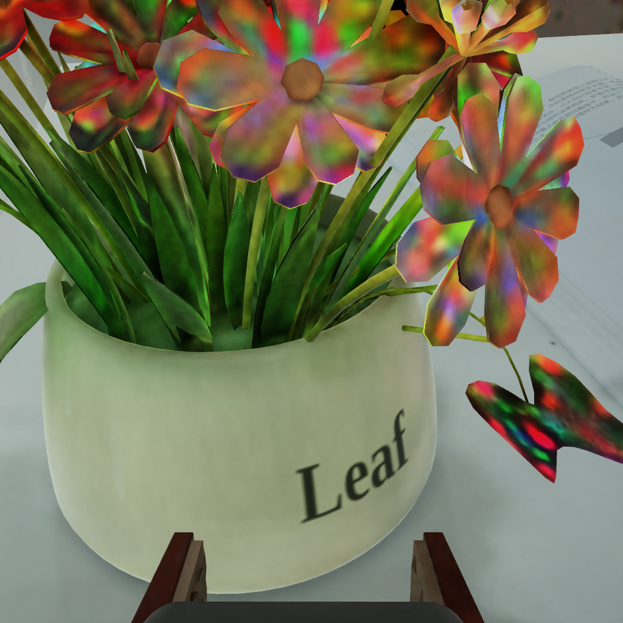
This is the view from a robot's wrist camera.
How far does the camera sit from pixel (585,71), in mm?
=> 415
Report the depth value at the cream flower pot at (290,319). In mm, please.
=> 147
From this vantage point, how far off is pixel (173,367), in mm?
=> 145
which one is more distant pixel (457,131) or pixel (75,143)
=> pixel (457,131)
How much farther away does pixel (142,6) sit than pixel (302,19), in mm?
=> 24
